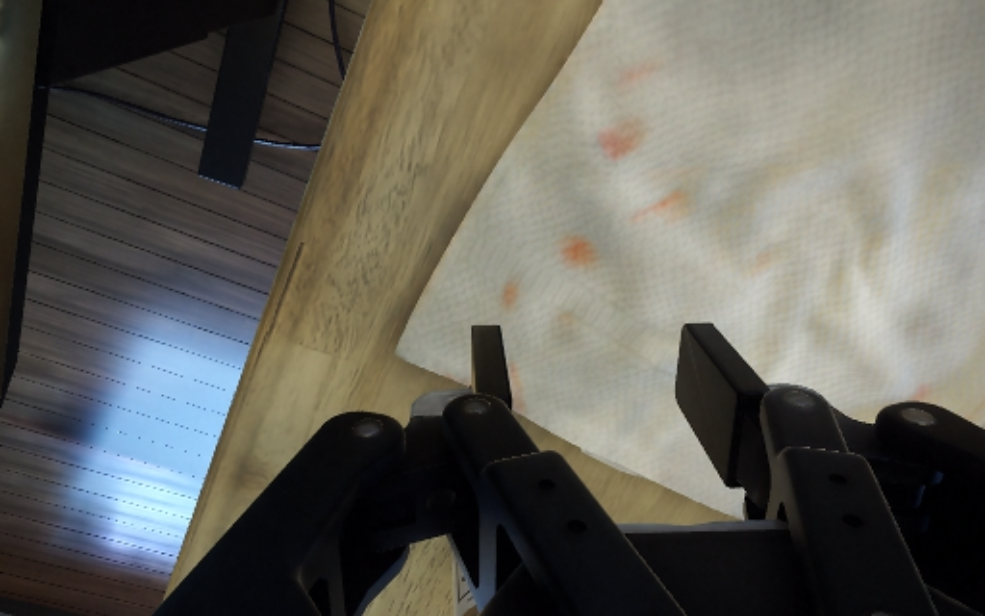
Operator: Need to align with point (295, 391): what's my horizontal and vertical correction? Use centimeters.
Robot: left by 11.3 cm, down by 9.2 cm
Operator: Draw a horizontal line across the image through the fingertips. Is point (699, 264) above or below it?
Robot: above
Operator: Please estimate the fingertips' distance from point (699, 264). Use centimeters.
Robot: roughly 17.3 cm
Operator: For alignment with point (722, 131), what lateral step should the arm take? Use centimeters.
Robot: right by 8.5 cm
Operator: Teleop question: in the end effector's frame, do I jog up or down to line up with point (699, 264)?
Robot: down
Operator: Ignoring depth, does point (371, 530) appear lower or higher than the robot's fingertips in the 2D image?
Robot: lower
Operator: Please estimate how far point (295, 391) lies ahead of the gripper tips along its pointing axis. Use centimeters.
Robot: roughly 15.5 cm
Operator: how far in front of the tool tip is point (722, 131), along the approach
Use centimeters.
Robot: roughly 15.0 cm
